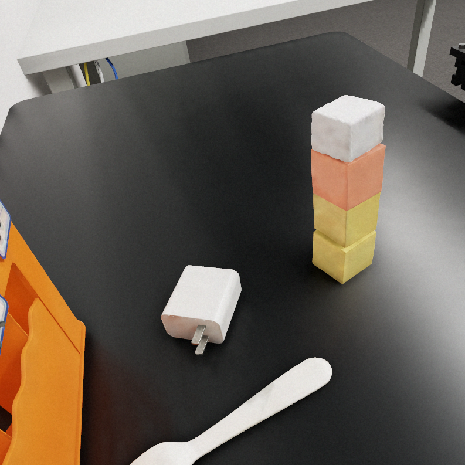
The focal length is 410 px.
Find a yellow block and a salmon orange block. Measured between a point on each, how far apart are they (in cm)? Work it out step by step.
Yellow block: at (353, 220), depth ≈ 29.0 cm
Salmon orange block: at (326, 183), depth ≈ 28.1 cm
Gap across the image ≈ 3.2 cm
Depth gap = 29.0 - 28.1 = 0.9 cm
Total distance = √(gap across the image² + depth gap²) = √(3.2² + 0.9²) = 3.3 cm
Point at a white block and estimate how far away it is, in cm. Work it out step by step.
Pixel: (332, 133)
Edge pixels: (311, 126), (382, 131)
Apparent size = √((382 - 311)² + (131 - 126)²) = 71 px
Physical size ≈ 4.6 cm
Distance = focal length · physical size / apparent size = 410 · 4.6 / 71 = 26.6 cm
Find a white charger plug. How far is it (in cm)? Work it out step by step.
Pixel: (206, 302)
Edge pixels: (187, 338), (222, 268)
Apparent size = √((222 - 187)² + (338 - 268)²) = 78 px
Physical size ≈ 5.9 cm
Distance = focal length · physical size / apparent size = 410 · 5.9 / 78 = 31.0 cm
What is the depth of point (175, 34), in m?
0.833
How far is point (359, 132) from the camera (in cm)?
24.8
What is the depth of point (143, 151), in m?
0.518
